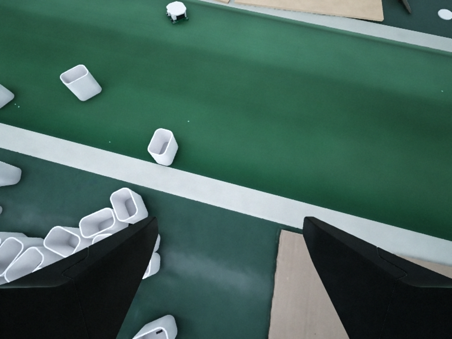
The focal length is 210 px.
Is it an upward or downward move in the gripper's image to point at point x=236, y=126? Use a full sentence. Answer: The gripper, to aim squarely at point x=236, y=126, must move in the image up.
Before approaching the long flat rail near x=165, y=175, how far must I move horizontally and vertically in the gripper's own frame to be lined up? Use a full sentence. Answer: The alignment correction needed for the long flat rail near x=165, y=175 in the gripper frame is 9.8 cm to the left and 4.5 cm down.
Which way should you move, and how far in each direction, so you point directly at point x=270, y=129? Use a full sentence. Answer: To line the gripper up with point x=270, y=129, it should move 7.5 cm to the right and 2.1 cm up.
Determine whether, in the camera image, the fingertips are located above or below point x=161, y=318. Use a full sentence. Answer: The fingertips appear above point x=161, y=318 in the camera image.
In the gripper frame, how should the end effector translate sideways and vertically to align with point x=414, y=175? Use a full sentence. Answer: To center point x=414, y=175 on the tool axis, the gripper moves 30.7 cm to the right and 4.8 cm down.
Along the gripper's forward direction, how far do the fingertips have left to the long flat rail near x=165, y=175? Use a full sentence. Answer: The fingertips would come level with the long flat rail near x=165, y=175 after a forward move of 21.8 cm.
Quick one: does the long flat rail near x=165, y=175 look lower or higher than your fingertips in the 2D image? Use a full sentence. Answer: The long flat rail near x=165, y=175 is higher in the 2D image.
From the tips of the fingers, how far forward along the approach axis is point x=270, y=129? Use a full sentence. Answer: The approach-axis offset between the TCP and point x=270, y=129 is 27.3 cm.
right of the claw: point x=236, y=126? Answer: yep
